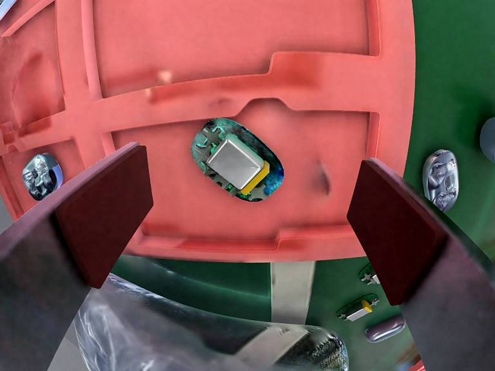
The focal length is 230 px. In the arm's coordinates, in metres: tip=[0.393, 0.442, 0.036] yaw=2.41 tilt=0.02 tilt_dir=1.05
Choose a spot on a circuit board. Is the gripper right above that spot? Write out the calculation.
Circuit board: pixel (247, 155)
Where the gripper would land: (253, 140)
Gap right in the picture ~ -0.002 m
Gap up in the picture ~ -0.005 m
Picture right, in the arm's axes = (cos(yaw), sin(yaw)) = (cos(2.41), sin(2.41)) = (-0.744, 0.668)
Picture up, in the arm's axes = (-sin(yaw), cos(yaw)) = (-0.668, -0.744)
Move = gap right * picture right + gap up * picture up = -0.002 * (-0.744, 0.668) + (-0.005) * (-0.668, -0.744) = (0.005, 0.002) m
Target = tip + move = (0.393, 0.442) + (0.005, 0.002) = (0.398, 0.444) m
Distance to move = sqrt(0.005**2 + 0.002**2) = 0.005 m
Lined up (within 0.02 m)? 0.005 < 0.02, so yes
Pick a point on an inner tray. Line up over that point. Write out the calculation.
Inner tray: pixel (42, 180)
Where the gripper would land: (253, 140)
Gap right in the picture ~ -0.168 m
Gap up in the picture ~ -0.033 m
Picture right, in the arm's axes = (cos(yaw), sin(yaw)) = (cos(2.41), sin(2.41)) = (-0.744, 0.668)
Picture up, in the arm's axes = (-sin(yaw), cos(yaw)) = (-0.668, -0.744)
Move = gap right * picture right + gap up * picture up = -0.168 * (-0.744, 0.668) + (-0.033) * (-0.668, -0.744) = (0.147, -0.088) m
Target = tip + move = (0.393, 0.442) + (0.147, -0.088) = (0.540, 0.354) m
Distance to move = sqrt(0.147**2 + (-0.088)**2) = 0.171 m
Lined up before the move (within 0.02 m)? 0.171 >= 0.02, so no
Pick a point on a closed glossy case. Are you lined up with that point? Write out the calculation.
Closed glossy case: pixel (374, 333)
Where the gripper would land: (253, 140)
Gap right in the picture ~ 0.186 m
Gap up in the picture ~ -0.251 m
Picture right, in the arm's axes = (cos(yaw), sin(yaw)) = (cos(2.41), sin(2.41)) = (-0.744, 0.668)
Picture up, in the arm's axes = (-sin(yaw), cos(yaw)) = (-0.668, -0.744)
Move = gap right * picture right + gap up * picture up = 0.186 * (-0.744, 0.668) + (-0.251) * (-0.668, -0.744) = (0.029, 0.311) m
Target = tip + move = (0.393, 0.442) + (0.029, 0.311) = (0.422, 0.753) m
Distance to move = sqrt(0.029**2 + 0.311**2) = 0.312 m
Lined up (within 0.02 m)? 0.312 >= 0.02, so no
